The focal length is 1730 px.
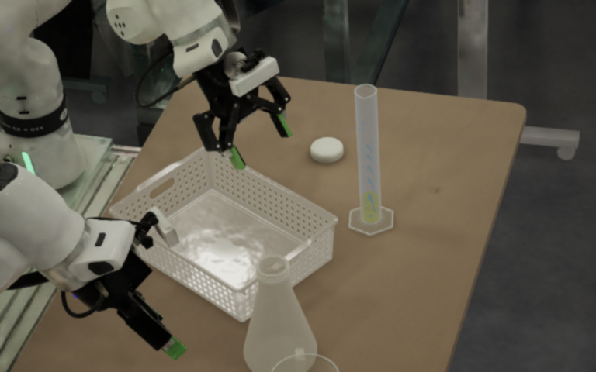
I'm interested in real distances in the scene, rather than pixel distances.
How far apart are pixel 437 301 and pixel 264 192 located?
37.6 cm

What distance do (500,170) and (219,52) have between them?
53.0 cm

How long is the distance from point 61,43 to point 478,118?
1.744 metres

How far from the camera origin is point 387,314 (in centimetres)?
248.9

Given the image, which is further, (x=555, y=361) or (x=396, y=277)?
(x=555, y=361)

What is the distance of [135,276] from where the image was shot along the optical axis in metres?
2.193

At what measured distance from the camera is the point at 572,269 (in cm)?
390.7

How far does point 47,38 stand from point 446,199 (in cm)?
190.0

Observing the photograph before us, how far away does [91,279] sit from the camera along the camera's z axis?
2.141 meters

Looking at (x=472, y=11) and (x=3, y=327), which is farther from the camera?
(x=472, y=11)

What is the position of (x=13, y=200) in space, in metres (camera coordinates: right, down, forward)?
(-0.340, 0.017, 2.072)

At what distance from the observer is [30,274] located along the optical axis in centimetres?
223.5

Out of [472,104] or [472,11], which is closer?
[472,104]

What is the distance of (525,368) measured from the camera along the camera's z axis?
3.662 m

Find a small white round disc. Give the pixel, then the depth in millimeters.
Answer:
(330, 148), 2788 millimeters

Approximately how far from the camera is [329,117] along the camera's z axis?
2.881 metres

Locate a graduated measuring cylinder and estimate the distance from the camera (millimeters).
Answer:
(366, 215), 2635 millimeters

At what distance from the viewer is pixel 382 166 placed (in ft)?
9.077

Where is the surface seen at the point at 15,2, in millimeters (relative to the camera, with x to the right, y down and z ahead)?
(-447, -290, 2736)
